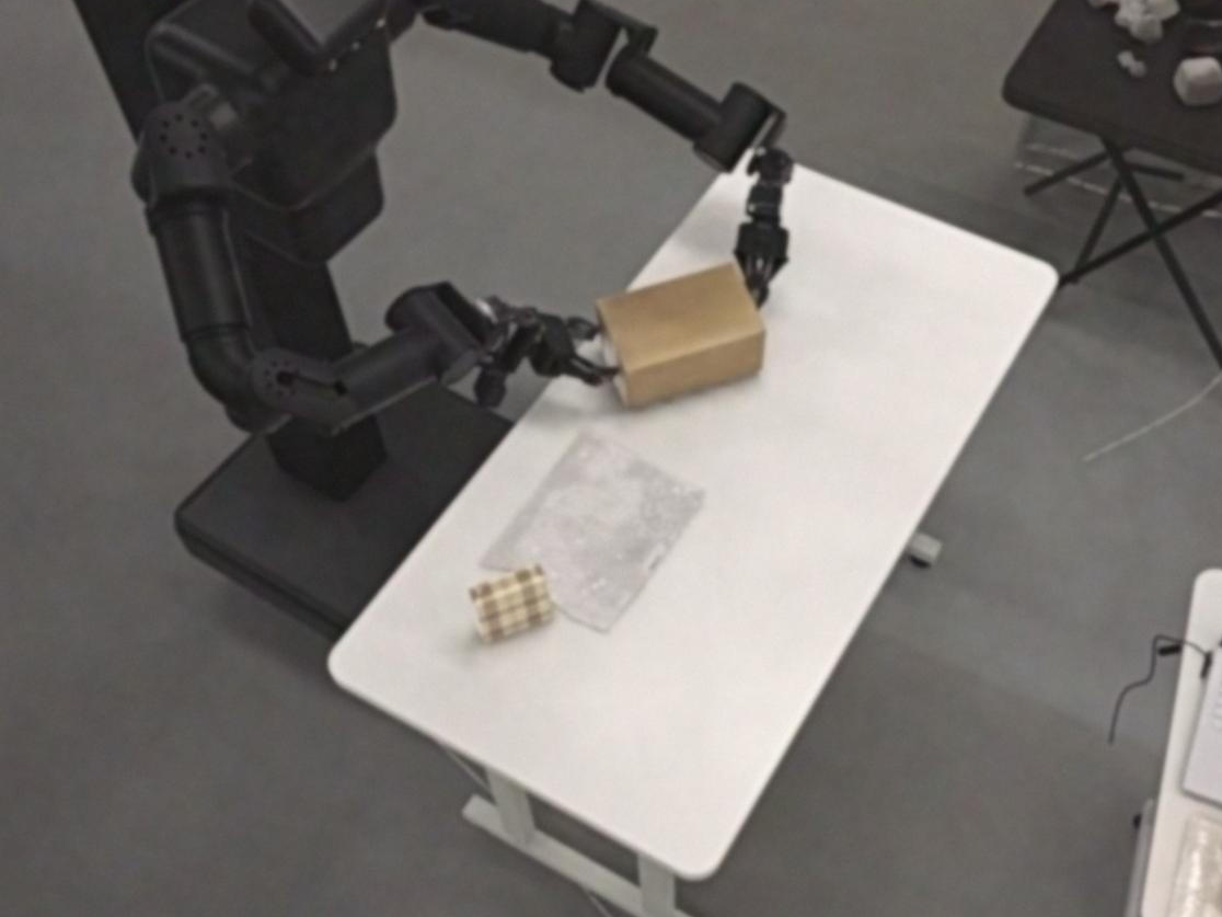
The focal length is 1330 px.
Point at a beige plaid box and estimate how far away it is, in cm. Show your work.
Pixel: (508, 600)
Edges: (475, 616), (548, 590)
Span in the image = √((548 − 475)² + (616 − 590)²) = 77 px
Physical span ≈ 10.2 cm
Distance from the camera = focal length × physical span / span in the image = 1330 × 10.2 / 77 = 176.2 cm
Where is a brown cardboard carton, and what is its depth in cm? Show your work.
Pixel: (728, 332)
Edges: (605, 357), (758, 312)
Span in the image = √((758 − 605)² + (357 − 312)²) = 159 px
Physical span ≈ 23.9 cm
Distance from the camera = focal length × physical span / span in the image = 1330 × 23.9 / 159 = 199.9 cm
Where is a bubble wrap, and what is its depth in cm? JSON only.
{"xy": [626, 525], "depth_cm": 191.0}
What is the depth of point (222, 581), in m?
2.81
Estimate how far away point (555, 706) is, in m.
1.76
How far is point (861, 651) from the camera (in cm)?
271.5
